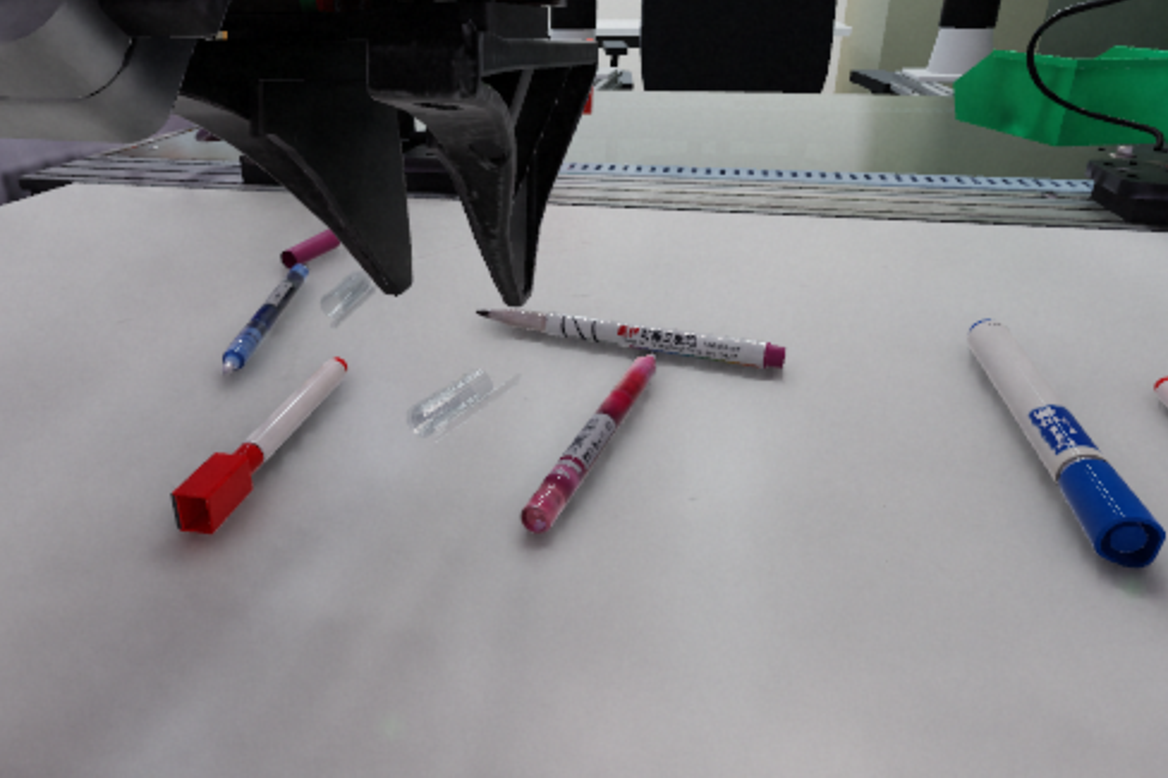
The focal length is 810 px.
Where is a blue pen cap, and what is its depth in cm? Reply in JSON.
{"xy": [1128, 535], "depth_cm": 21.7}
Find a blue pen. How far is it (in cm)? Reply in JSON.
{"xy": [245, 341], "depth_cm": 34.2}
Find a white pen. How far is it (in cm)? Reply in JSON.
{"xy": [1037, 420], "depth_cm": 26.8}
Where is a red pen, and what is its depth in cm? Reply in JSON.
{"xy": [542, 513], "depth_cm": 23.1}
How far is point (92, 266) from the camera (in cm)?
46.6
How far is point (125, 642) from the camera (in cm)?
19.9
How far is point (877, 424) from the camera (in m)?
0.291
